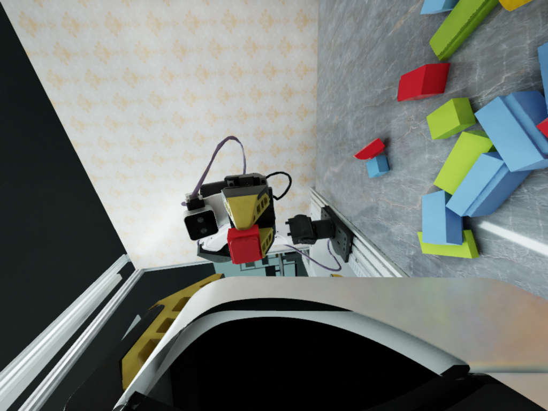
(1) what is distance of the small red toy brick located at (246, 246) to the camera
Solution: 6.7 inches from the camera.
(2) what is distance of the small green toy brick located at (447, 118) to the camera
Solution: 7.9 inches from the camera.
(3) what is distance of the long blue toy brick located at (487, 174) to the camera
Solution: 6.5 inches from the camera.
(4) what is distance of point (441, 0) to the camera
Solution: 7.6 inches from the camera.
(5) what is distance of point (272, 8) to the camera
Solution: 23.4 inches from the camera.
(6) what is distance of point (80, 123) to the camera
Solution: 25.7 inches from the camera.
